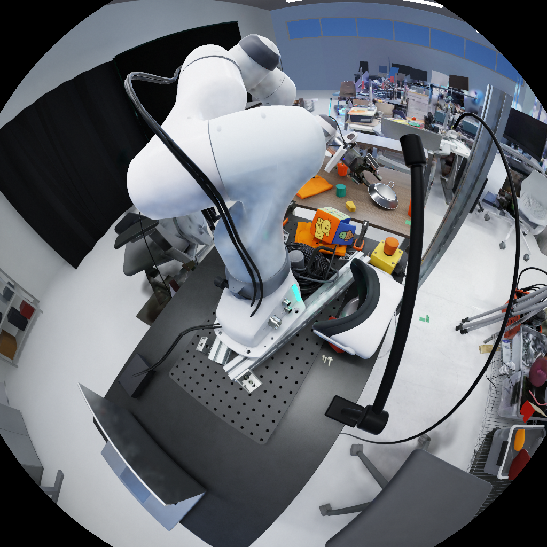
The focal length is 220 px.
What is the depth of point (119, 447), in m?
0.23
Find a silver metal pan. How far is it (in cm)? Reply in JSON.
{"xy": [376, 192], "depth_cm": 70.3}
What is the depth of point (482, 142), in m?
0.14
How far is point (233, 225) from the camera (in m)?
0.25
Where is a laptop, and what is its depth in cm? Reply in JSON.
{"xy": [147, 484], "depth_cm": 18.2}
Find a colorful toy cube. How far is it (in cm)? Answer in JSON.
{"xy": [329, 226], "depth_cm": 56.4}
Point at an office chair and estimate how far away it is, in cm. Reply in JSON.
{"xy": [420, 471], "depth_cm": 36.5}
